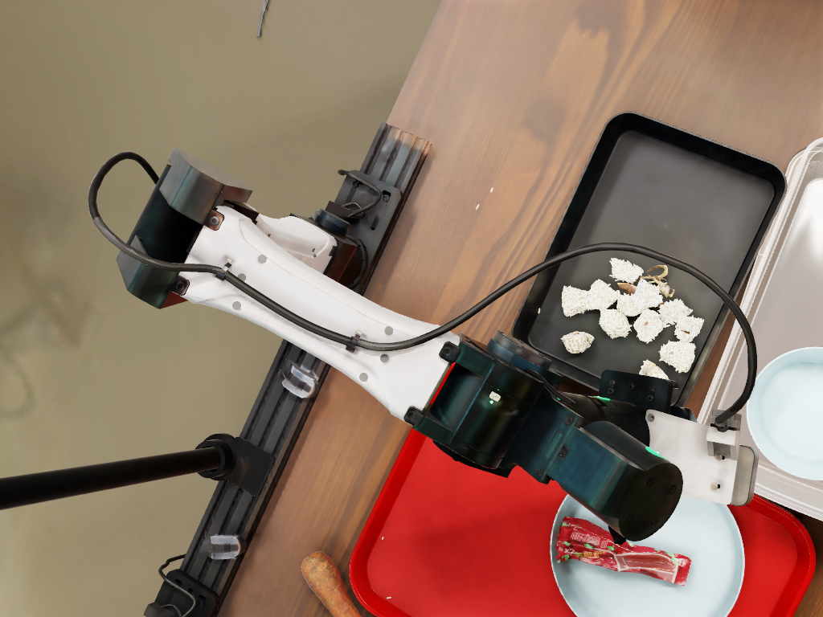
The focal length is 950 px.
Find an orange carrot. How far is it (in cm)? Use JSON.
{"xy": [323, 570], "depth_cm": 102.3}
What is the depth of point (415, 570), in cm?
101.9
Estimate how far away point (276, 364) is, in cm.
107.3
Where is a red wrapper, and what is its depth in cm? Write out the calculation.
Pixel: (585, 541)
Opposite edges: (557, 538), (691, 563)
Size in pixels = √((691 − 557)² + (563 − 538)²) = 136 px
Physical size ≈ 13.1 cm
Distance from the camera = focal length × physical size ÷ size in pixels = 950 × 13.1 ÷ 136 = 91.5 cm
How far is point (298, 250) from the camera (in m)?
0.824
